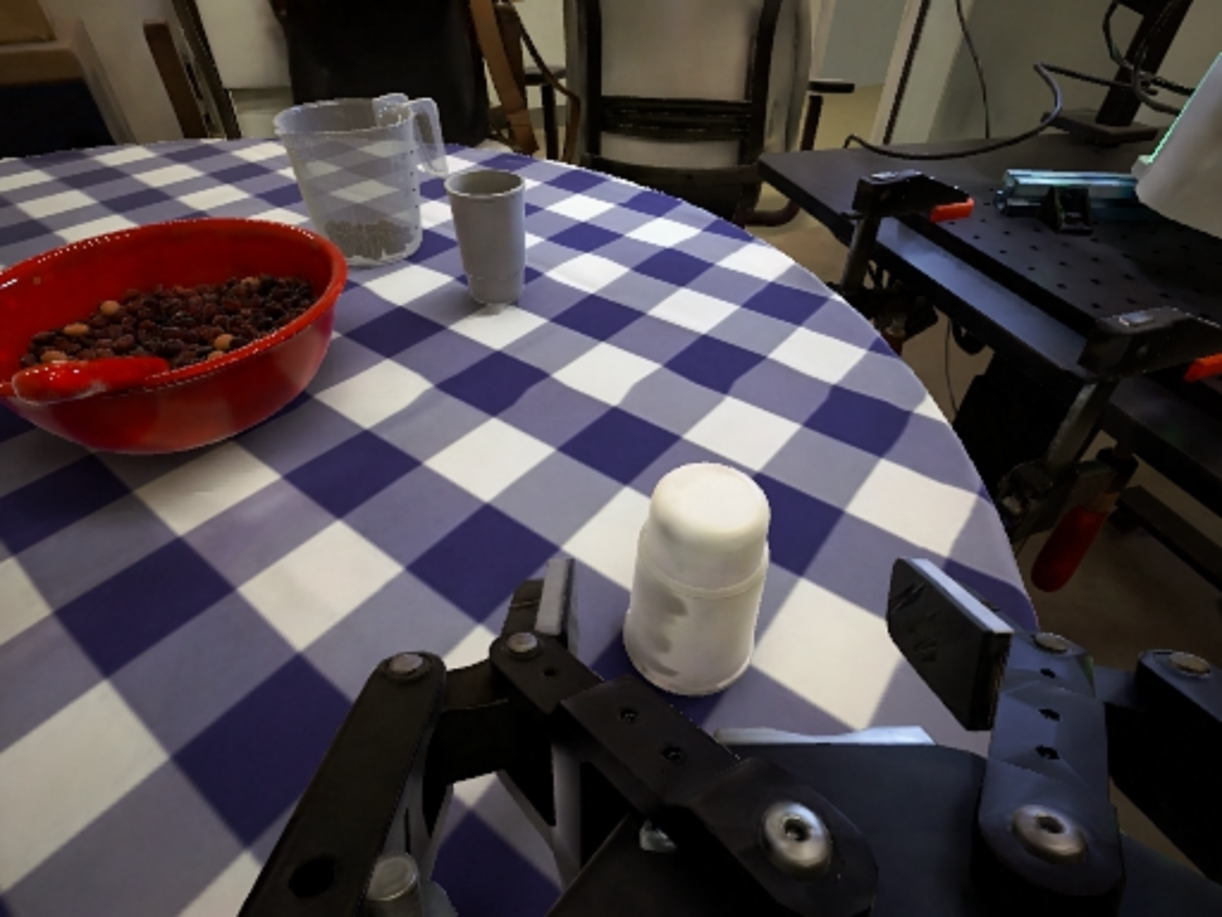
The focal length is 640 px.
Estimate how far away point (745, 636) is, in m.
0.197
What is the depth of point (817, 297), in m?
0.408
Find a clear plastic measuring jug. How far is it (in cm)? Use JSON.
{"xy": [366, 201], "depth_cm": 39.8}
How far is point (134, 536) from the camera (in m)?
0.252
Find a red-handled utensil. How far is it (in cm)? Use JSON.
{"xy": [72, 383], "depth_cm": 18.3}
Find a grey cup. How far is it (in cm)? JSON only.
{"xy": [502, 218], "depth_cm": 35.1}
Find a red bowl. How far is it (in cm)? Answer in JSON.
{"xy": [235, 404], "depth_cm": 26.7}
